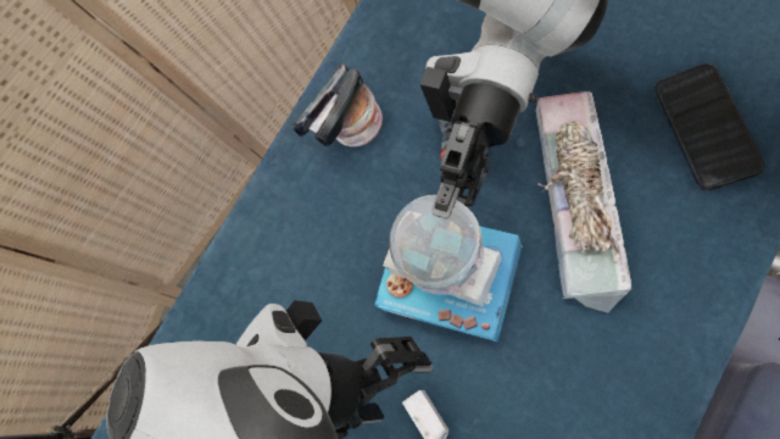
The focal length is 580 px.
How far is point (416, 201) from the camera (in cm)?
67.1
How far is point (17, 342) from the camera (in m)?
1.28
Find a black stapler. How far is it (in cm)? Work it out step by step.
Location: (332, 107)
Endpoints: (312, 134), (360, 73)
Apparent span = sqrt((360 - 312)^2 + (134 - 73)^2) = 78 px
True span: about 11.2 cm
Depth = focal length * true span / apparent span = 580 * 11.2 / 78 = 83.3 cm
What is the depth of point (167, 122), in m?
1.37
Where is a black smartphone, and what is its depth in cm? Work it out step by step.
Location: (695, 128)
Endpoints: (683, 70), (734, 182)
Apparent span = sqrt((734 - 683)^2 + (182 - 70)^2) = 123 px
True span: about 17.1 cm
Depth = focal length * true span / apparent span = 580 * 17.1 / 123 = 80.6 cm
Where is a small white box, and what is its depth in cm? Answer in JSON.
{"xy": [423, 415], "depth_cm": 74.0}
